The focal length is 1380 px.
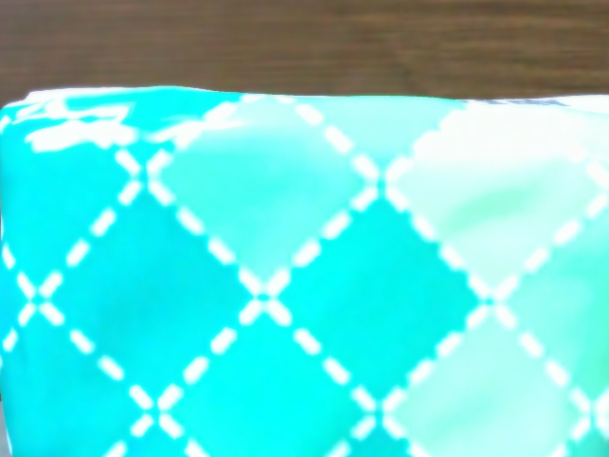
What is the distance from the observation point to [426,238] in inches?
3.52

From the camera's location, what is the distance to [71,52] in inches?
7.17

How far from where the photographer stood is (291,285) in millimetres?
90

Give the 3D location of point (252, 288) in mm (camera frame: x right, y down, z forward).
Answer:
(-3, 4, 90)

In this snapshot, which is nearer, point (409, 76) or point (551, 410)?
point (551, 410)

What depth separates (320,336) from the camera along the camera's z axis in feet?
0.295

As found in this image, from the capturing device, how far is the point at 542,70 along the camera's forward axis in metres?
0.179

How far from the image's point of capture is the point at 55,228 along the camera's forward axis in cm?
9.1

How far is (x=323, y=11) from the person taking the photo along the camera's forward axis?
0.592 ft

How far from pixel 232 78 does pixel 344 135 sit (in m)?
0.094

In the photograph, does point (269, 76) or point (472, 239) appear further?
point (269, 76)

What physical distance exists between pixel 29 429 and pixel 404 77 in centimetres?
9.9

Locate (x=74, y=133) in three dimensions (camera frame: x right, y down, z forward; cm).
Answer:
(-1.5, -0.6, 9.1)

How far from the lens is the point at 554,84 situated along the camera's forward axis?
7.06 inches

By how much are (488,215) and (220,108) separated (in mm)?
19

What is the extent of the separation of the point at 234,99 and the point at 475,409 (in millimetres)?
26

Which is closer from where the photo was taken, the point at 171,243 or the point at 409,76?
the point at 171,243

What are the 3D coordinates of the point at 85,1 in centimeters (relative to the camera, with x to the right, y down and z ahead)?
(-2.8, -2.9, 18.2)

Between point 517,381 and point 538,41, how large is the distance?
0.096 meters

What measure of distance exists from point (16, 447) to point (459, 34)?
10.3cm

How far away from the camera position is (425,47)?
7.08 inches
